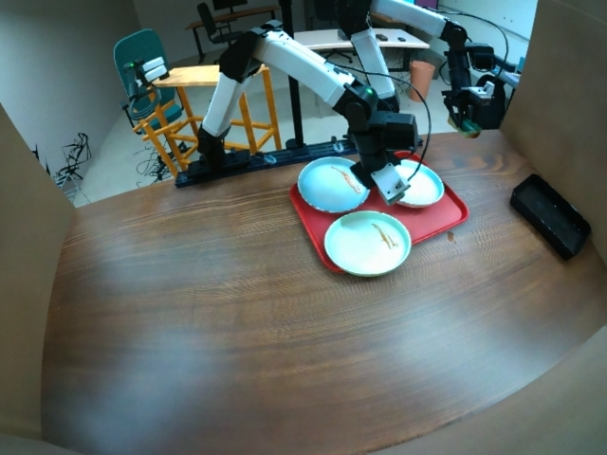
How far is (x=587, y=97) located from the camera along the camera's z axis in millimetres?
437

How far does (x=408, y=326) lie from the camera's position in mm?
491

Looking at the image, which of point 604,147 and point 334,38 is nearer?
point 604,147

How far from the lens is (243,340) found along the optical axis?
1.650 feet

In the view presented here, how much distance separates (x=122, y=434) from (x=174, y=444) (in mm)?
128

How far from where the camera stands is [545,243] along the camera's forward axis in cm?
55.9

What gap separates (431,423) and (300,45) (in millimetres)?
708

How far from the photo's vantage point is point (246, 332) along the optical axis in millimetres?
514

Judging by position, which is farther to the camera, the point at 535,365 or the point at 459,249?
the point at 459,249

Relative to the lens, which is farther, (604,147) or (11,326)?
(604,147)

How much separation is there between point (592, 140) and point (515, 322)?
0.593 m

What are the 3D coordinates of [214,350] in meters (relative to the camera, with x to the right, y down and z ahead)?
(-0.173, 0.240, 0.493)

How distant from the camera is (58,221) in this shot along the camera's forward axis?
706 millimetres

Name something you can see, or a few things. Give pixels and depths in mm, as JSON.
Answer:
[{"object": "white plate", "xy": [363, 243], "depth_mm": 603}, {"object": "black tray", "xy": [569, 245], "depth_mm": 536}]

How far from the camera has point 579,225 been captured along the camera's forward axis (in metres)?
0.556

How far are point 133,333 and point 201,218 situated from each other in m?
0.344

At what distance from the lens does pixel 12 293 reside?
1.421ft

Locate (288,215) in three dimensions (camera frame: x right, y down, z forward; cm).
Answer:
(-3.6, -2.9, 69.1)
